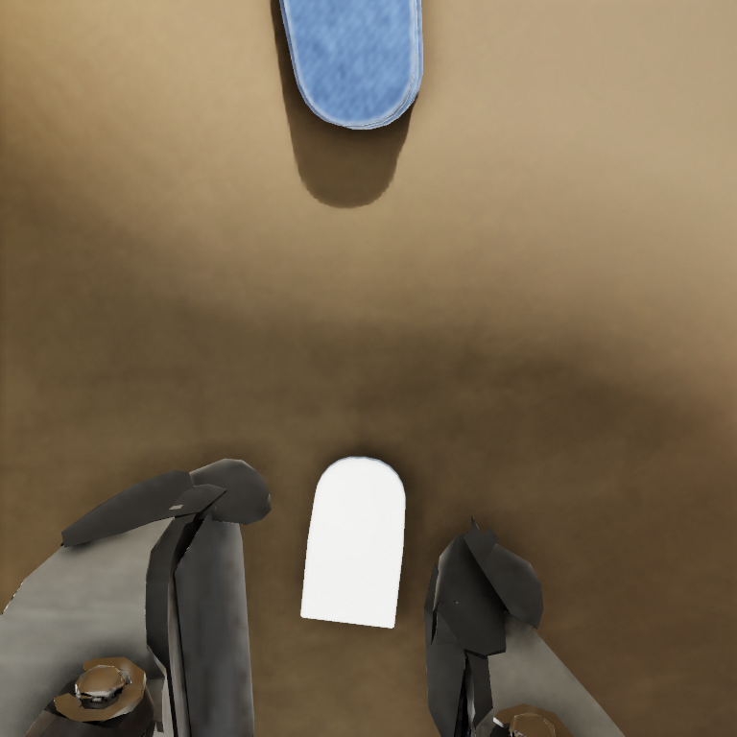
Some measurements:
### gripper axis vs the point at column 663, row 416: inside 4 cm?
No.

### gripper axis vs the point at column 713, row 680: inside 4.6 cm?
No.

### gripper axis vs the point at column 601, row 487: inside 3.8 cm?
No.

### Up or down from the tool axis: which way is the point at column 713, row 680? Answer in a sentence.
In the gripper's own frame, pointing straight at the point at column 713, row 680 requires the gripper to move down.

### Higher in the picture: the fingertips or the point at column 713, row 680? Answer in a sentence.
The fingertips are higher in the picture.

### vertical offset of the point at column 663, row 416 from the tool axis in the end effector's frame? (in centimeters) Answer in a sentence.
The TCP, moving up or down in the tool frame to center on the point at column 663, row 416, needs to go 2.3 cm up.

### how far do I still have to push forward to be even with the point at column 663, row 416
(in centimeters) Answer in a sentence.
Along the tool axis, the point at column 663, row 416 sits beyond the tool tip by 1.6 cm.

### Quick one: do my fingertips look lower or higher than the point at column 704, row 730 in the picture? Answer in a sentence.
The fingertips are higher in the picture.

